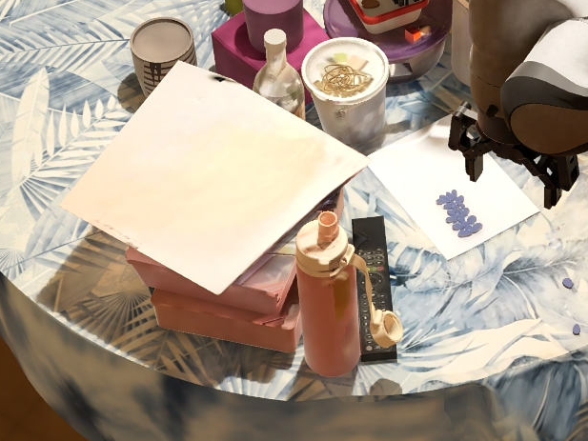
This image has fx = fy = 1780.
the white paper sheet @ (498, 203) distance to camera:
2.4 meters
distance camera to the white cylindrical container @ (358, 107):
2.4 meters
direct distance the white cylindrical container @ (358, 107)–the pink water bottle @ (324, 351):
0.4 meters
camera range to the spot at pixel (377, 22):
2.4 meters
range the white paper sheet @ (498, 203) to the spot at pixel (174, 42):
0.5 meters
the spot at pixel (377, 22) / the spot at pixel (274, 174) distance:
0.3 meters
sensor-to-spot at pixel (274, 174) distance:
2.2 meters
